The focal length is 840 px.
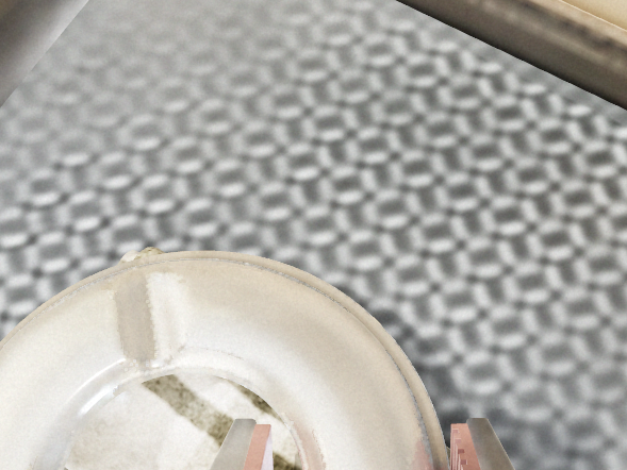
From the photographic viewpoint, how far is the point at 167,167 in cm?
24.7

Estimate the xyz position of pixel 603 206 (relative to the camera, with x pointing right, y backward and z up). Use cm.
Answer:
(8.2, -23.6, 0.8)

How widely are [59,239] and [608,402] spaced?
156mm

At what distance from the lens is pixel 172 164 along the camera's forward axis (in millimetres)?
248

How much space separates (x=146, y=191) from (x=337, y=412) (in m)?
0.112

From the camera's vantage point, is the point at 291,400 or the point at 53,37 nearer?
the point at 291,400

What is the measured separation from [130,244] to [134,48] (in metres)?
0.064

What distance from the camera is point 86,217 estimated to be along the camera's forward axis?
0.242 m

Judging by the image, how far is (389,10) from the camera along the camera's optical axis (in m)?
0.265

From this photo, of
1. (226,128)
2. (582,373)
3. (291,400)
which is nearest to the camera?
(291,400)

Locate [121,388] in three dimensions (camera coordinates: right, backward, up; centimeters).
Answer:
(-3.7, -16.5, -3.0)

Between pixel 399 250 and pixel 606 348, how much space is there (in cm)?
6.2

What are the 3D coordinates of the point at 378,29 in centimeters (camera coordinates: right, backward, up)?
(2.0, -26.3, 6.3)

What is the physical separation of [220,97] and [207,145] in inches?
0.64

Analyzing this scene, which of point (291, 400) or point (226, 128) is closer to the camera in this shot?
point (291, 400)

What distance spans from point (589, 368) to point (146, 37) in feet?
0.535

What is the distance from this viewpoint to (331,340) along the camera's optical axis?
0.162m

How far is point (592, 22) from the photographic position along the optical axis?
242 mm

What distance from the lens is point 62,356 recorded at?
0.164m

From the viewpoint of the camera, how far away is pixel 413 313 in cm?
22.7

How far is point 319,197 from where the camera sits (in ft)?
0.792

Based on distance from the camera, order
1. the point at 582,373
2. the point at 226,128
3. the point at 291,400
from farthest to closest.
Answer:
1. the point at 226,128
2. the point at 582,373
3. the point at 291,400

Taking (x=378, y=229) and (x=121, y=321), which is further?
(x=378, y=229)
